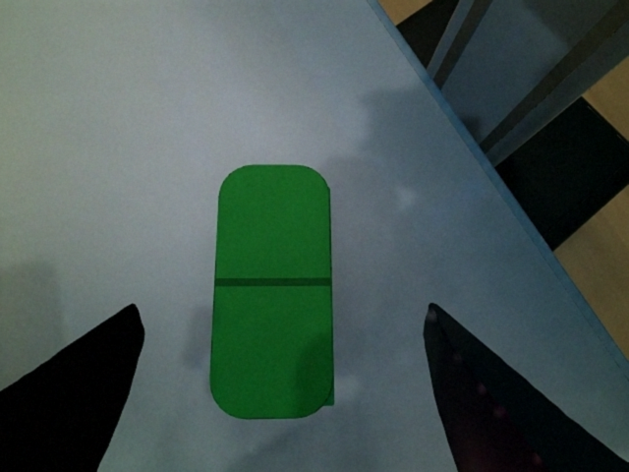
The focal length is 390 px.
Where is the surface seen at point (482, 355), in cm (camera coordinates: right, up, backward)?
(3.0, -2.2, -7.0)

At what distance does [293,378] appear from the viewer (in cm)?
8.6

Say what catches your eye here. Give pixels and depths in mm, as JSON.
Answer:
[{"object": "green block", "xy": [258, 335], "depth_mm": 88}]

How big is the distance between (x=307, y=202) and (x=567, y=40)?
0.40 meters

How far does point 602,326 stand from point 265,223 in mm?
140

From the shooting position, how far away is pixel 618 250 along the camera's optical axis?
3.075ft

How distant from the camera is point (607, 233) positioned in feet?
3.10

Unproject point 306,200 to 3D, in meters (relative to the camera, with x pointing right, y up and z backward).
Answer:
(-0.002, 0.009, -0.096)

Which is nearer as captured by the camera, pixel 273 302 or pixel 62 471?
pixel 62 471

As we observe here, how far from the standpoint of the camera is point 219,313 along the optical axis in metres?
0.09

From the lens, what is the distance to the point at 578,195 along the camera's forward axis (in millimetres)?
685

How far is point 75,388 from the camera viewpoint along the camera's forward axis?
0.07 m

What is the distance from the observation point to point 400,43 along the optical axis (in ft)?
0.57

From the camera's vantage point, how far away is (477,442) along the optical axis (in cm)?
6.6

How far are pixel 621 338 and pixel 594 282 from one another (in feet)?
0.45

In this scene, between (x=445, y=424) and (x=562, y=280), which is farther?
(x=562, y=280)

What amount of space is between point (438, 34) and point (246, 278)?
2.682ft

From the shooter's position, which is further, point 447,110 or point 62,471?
point 447,110
